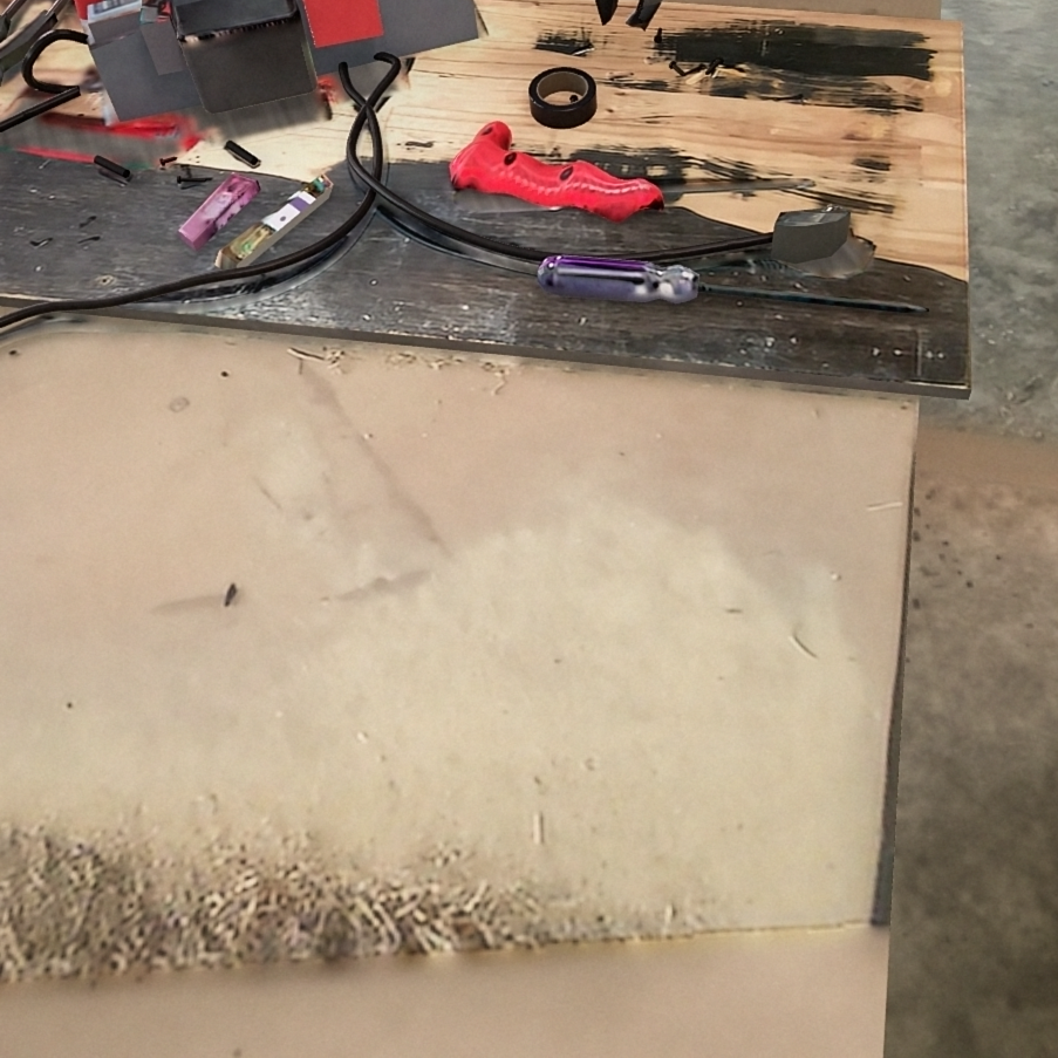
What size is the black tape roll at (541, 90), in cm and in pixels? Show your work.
Physical span ~ 4.6 cm
Edge pixels: (529, 100), (596, 95)
Span in the image = sqrt((596 - 529)**2 + (100 - 95)**2) = 67 px
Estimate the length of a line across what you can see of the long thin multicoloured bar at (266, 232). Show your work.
Physical span ~ 9.6 cm
Edge pixels: (220, 268), (332, 183)
Span in the image = sqrt((332 - 220)**2 + (268 - 183)**2) = 141 px
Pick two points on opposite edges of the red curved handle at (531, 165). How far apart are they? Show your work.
Physical span ~ 14.1 cm
Edge pixels: (460, 150), (661, 194)
Span in the image = sqrt((661 - 460)**2 + (194 - 150)**2) = 206 px
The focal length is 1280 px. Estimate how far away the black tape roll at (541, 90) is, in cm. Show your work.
Distance from the camera = focal length * physical span / span in the image = 1280 * 4.6 / 67 = 87.9 cm
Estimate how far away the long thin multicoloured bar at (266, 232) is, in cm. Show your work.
Distance from the camera = focal length * physical span / span in the image = 1280 * 9.6 / 141 = 87.1 cm
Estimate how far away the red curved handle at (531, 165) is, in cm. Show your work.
Distance from the camera = focal length * physical span / span in the image = 1280 * 14.1 / 206 = 87.6 cm
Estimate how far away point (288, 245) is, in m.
0.846
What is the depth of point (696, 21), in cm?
96.8
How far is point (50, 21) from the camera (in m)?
0.988
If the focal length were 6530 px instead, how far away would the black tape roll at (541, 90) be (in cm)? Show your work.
Distance from the camera = focal length * physical span / span in the image = 6530 * 4.6 / 67 = 448.3 cm
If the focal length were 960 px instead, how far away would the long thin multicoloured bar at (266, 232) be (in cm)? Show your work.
Distance from the camera = focal length * physical span / span in the image = 960 * 9.6 / 141 = 65.4 cm
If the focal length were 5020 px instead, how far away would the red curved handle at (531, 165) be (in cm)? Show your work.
Distance from the camera = focal length * physical span / span in the image = 5020 * 14.1 / 206 = 343.6 cm
